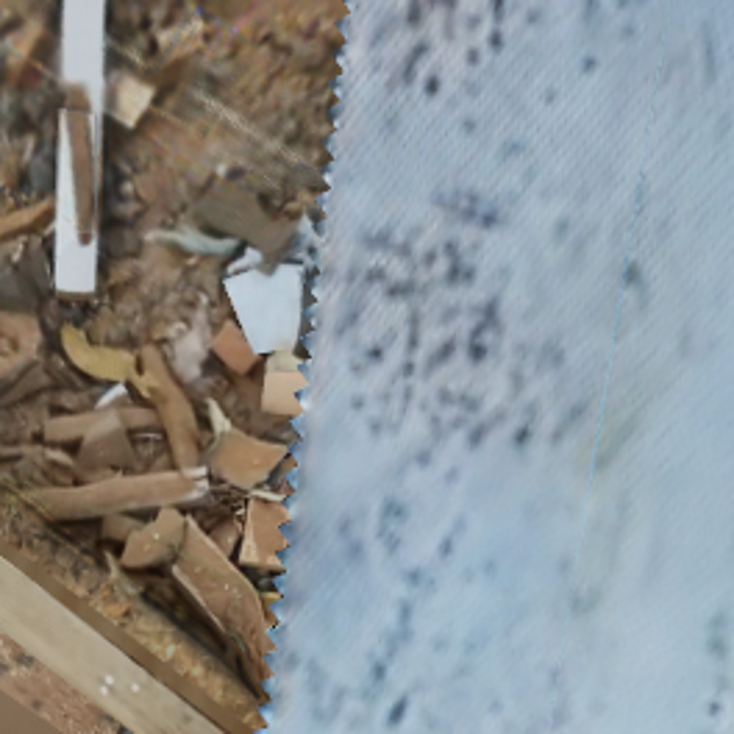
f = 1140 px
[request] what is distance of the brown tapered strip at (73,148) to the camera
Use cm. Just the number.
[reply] 105.1
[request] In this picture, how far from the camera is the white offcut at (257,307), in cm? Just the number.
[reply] 104.7
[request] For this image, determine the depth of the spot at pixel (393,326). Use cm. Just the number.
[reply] 15.2
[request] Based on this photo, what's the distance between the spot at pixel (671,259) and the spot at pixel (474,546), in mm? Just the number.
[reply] 46
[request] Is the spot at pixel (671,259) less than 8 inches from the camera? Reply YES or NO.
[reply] YES.
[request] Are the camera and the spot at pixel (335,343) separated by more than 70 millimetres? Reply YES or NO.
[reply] YES.
